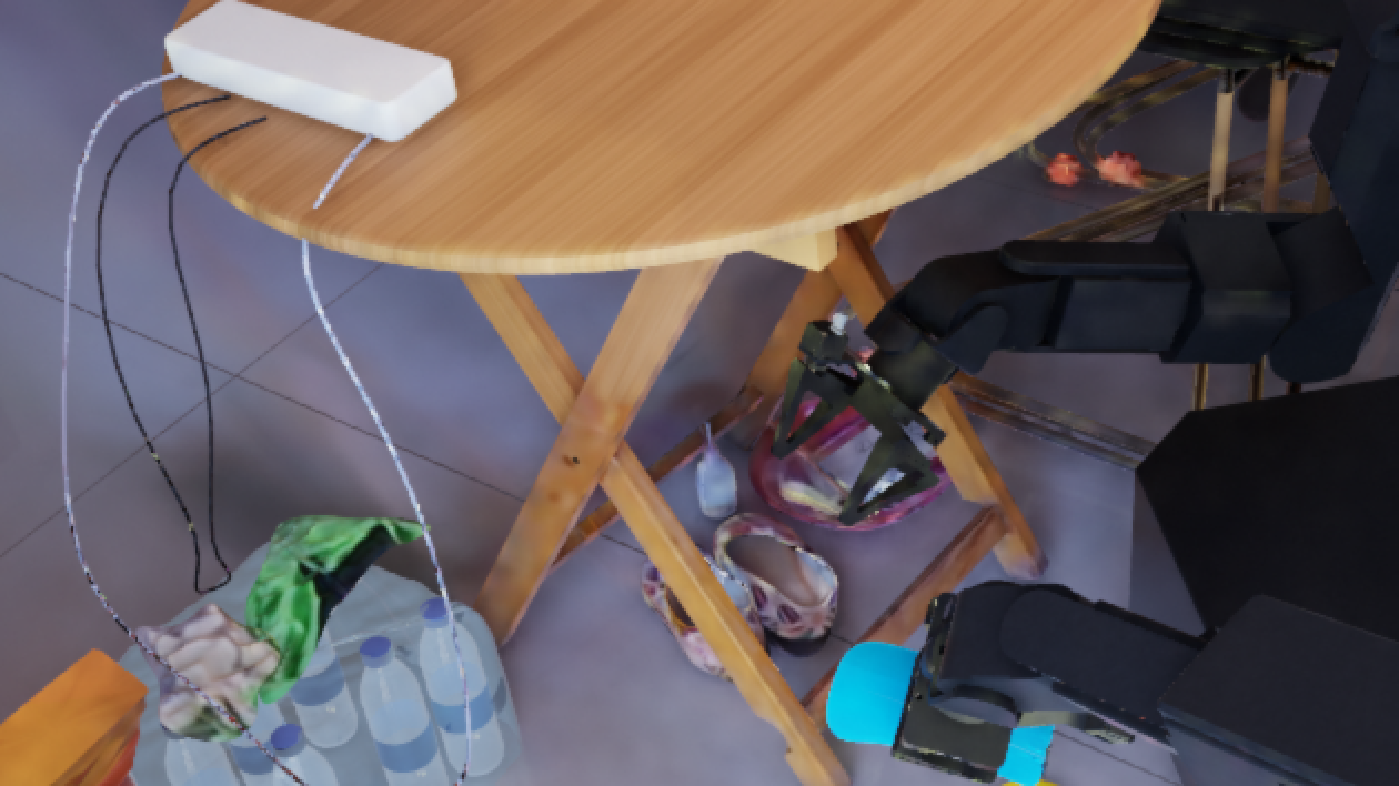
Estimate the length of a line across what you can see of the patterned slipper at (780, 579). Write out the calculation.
Actual size ≈ 8.0 cm
Endpoints: (753, 598), (818, 555)
Size in pixels = √((818 - 753)² + (598 - 555)²) = 78 px
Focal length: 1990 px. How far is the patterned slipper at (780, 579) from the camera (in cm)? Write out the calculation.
Depth = focal length · actual size / size in pixels = 1990 · 8.0 / 78 = 204.1 cm
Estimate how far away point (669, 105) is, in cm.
133.3
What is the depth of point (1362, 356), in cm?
209.3
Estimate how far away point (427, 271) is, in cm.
251.2
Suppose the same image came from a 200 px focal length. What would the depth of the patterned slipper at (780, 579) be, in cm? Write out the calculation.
Depth = focal length · actual size / size in pixels = 200 · 8.0 / 78 = 20.5 cm
